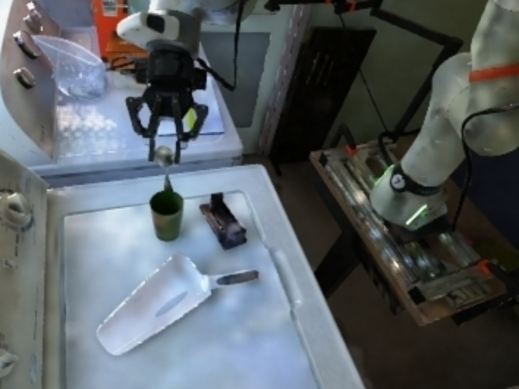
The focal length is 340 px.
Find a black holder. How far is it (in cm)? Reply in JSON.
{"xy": [233, 238], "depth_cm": 74.6}
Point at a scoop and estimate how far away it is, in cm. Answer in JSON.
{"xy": [128, 314], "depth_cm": 63.0}
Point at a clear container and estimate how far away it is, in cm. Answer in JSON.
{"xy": [74, 60], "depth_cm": 101.1}
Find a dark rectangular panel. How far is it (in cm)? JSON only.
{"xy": [310, 126], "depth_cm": 208.1}
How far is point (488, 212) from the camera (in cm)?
103.3
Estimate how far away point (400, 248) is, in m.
0.89
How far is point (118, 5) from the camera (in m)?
1.01
